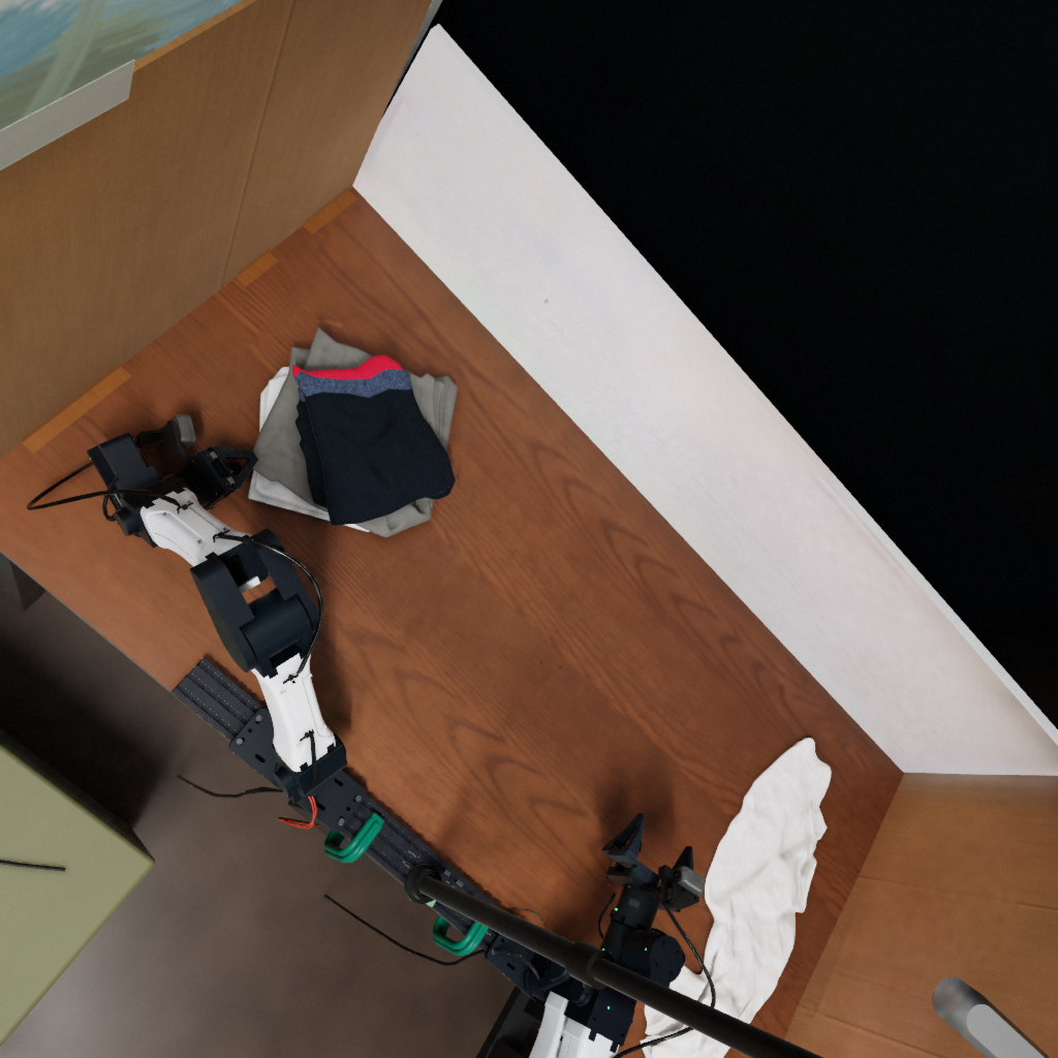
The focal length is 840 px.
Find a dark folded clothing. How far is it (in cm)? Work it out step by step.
Location: (367, 455)
Edges: (349, 368), (390, 513)
Apparent size = sqrt((390 - 349)^2 + (513 - 368)^2) = 151 px
True size ≈ 22.4 cm
Distance = focal length * true size / apparent size = 840 * 22.4 / 151 = 124.6 cm
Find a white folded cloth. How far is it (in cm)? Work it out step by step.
Location: (276, 490)
Edges: (250, 483), (327, 520)
Apparent size = sqrt((327 - 250)^2 + (520 - 483)^2) = 85 px
True size ≈ 12.5 cm
Distance = focal length * true size / apparent size = 840 * 12.5 / 85 = 123.5 cm
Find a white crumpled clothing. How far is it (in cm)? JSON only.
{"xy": [774, 873], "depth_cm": 155.2}
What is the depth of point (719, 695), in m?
1.601
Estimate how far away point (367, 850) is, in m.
1.208
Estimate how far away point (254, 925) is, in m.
1.805
